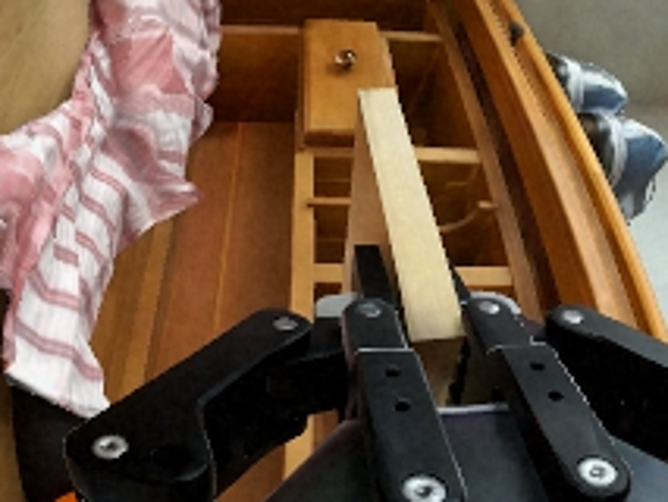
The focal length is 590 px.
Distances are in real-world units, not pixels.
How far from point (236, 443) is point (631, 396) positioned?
0.08 meters

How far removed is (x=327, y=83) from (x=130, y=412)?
52.1 centimetres

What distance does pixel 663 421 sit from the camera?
0.11 metres

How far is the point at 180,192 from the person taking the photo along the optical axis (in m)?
0.43

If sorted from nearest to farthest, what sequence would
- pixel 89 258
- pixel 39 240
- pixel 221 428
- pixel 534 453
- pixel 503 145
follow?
pixel 534 453
pixel 221 428
pixel 39 240
pixel 89 258
pixel 503 145

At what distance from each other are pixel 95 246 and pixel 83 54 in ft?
0.41

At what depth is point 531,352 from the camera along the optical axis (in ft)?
0.34

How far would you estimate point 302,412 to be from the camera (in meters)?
0.12

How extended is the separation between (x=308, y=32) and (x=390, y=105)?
48.2 centimetres

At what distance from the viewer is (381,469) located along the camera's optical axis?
0.08 meters

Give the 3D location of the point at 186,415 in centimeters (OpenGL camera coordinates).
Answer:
(-2.3, -2.7, -9.1)

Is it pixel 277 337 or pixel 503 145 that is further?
pixel 503 145

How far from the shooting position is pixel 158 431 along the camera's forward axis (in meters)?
0.09

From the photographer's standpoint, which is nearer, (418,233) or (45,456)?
(418,233)

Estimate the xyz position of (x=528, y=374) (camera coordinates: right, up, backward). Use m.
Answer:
(0.034, -0.022, -0.098)

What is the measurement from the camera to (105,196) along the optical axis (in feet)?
1.21

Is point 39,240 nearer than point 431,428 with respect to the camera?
No

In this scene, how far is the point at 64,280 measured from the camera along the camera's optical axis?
29.3cm

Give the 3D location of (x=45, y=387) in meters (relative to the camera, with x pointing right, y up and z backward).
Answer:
(-0.138, -0.069, -0.260)

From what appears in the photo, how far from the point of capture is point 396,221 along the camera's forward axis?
154 millimetres

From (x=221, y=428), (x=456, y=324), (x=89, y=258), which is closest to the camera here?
(x=221, y=428)

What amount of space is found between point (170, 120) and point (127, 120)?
0.126ft

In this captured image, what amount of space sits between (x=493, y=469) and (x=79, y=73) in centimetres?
34.1
